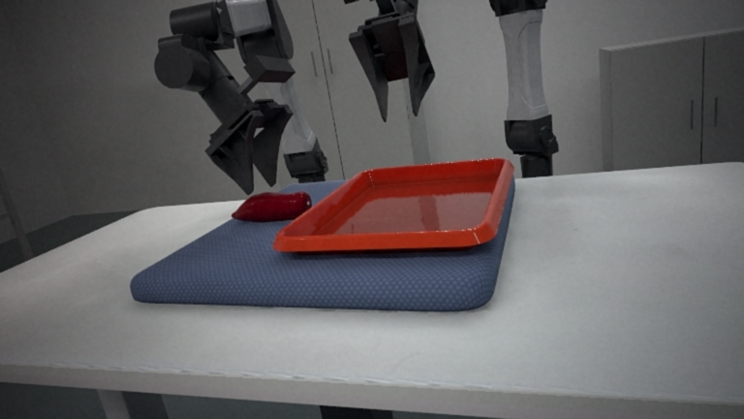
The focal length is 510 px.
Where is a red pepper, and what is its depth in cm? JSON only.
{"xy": [289, 208], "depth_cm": 74.4}
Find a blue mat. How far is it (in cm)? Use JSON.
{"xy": [447, 280], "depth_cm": 48.1}
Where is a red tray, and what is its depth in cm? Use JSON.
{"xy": [407, 217], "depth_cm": 67.1}
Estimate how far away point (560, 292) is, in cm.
49.1
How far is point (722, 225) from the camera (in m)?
0.579
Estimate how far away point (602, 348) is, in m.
0.396
